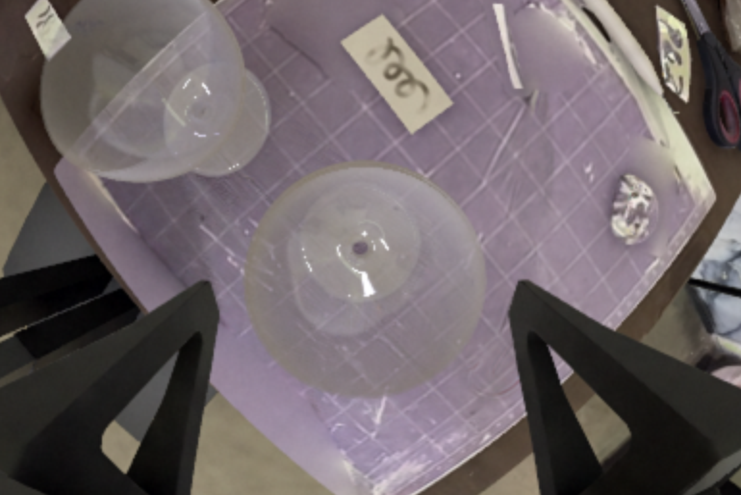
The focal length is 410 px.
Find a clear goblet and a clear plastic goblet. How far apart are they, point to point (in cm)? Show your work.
Clear goblet: pixel (306, 245), depth ≈ 17.8 cm
Clear plastic goblet: pixel (179, 62), depth ≈ 17.7 cm
Difference in the image plane ≈ 10.9 cm
Depth difference = 17.8 - 17.7 = 0.1 cm
Total distance = √(difference in the image plane² + depth difference²) = √(10.9² + 0.1²) = 10.9 cm
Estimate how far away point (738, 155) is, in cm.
23.1
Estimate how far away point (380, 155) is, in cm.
22.1
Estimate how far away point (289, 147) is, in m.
0.219
